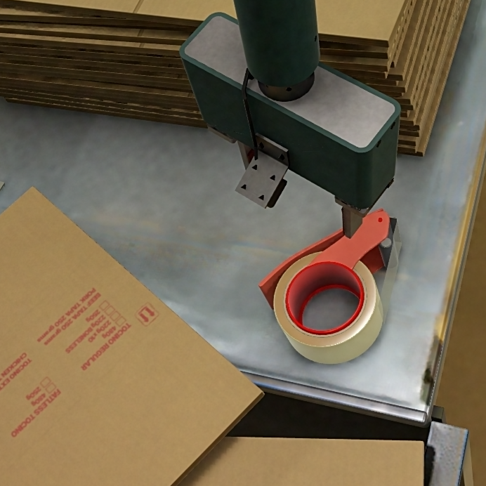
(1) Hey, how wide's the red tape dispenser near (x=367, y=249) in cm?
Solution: 13.3
